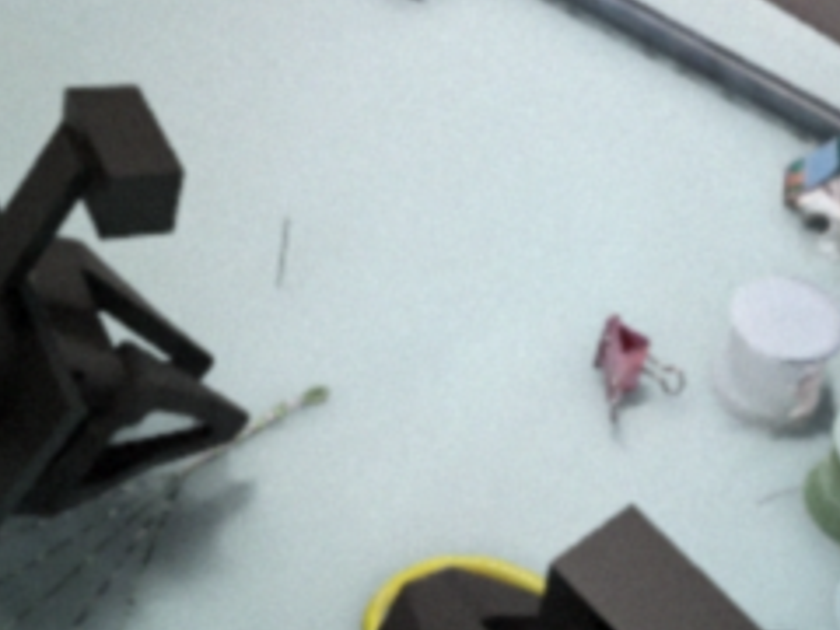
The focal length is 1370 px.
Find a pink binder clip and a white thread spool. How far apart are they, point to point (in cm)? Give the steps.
Pink binder clip: at (621, 362), depth ~ 56.2 cm
White thread spool: at (754, 372), depth ~ 56.7 cm
Gap in the image plane ~ 5.6 cm
Depth gap = 56.7 - 56.2 = 0.5 cm
Straight-line distance = sqrt(gap in the image plane**2 + depth gap**2) = sqrt(5.6**2 + 0.5**2) = 5.6 cm
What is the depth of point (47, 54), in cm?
67.8
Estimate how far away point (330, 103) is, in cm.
68.3
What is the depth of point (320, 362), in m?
0.58
